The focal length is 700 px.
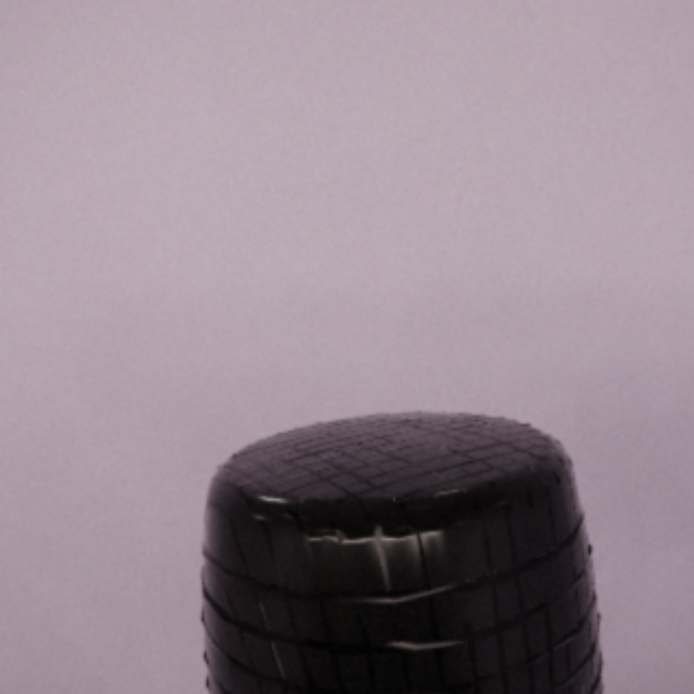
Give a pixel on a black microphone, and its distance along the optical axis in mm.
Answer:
(334,572), 51 mm

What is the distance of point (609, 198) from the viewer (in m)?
0.326

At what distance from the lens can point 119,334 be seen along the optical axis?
380 mm

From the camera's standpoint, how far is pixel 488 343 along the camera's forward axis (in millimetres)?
354

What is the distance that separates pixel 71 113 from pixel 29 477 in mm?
225

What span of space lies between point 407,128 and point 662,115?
0.412ft

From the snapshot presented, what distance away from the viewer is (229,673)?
5.7cm

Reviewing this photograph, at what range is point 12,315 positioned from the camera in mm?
385

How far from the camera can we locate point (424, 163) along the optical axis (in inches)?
13.18

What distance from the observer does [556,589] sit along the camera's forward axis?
0.054m

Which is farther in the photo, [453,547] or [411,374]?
[411,374]

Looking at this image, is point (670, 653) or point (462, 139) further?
point (670, 653)

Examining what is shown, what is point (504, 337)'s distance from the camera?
352 mm

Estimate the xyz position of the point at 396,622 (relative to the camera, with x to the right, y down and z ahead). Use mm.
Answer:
(4, 21, 50)

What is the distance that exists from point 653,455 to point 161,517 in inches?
11.48

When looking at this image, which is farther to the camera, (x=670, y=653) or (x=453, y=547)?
(x=670, y=653)

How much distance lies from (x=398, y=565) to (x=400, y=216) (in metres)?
0.305

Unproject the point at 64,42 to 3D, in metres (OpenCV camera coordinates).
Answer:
(-0.152, -0.170, 0.339)
